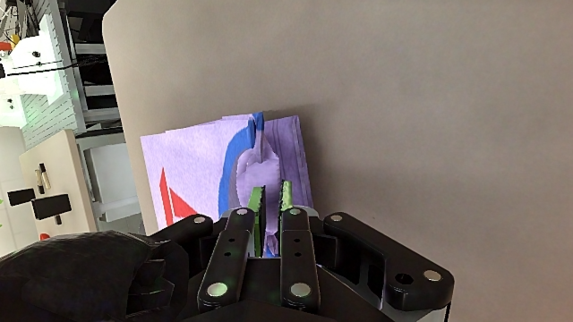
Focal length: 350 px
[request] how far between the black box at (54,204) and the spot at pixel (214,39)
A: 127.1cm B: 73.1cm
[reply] A
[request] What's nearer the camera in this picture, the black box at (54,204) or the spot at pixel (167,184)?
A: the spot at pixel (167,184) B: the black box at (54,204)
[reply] A
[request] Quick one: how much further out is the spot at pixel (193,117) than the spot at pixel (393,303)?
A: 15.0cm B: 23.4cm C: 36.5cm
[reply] B
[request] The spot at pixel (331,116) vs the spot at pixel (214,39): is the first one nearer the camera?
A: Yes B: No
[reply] A
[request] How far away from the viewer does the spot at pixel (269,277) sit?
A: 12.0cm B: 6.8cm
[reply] A
